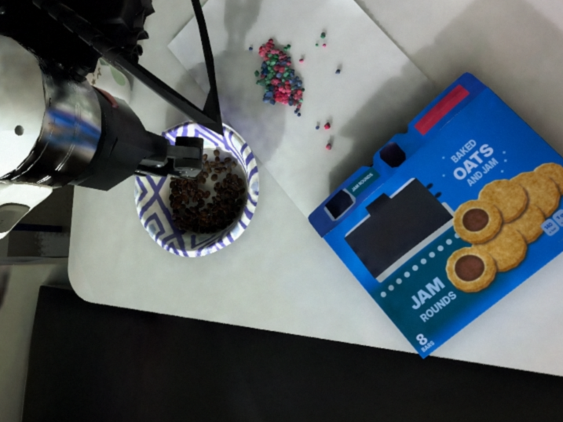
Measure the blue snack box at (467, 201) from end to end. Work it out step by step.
Physical size ≈ 19.7 cm
Edge pixels: (364, 288), (543, 139)
Size in pixels = √((543 − 364)² + (288 − 139)²) = 233 px
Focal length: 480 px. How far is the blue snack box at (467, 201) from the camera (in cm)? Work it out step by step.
Depth = focal length × physical size / size in pixels = 480 × 19.7 / 233 = 40.6 cm
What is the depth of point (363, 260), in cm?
44.3
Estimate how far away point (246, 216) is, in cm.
49.0
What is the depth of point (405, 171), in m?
0.43
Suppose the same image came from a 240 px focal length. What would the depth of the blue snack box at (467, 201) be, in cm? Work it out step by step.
Depth = focal length × physical size / size in pixels = 240 × 19.7 / 233 = 20.3 cm
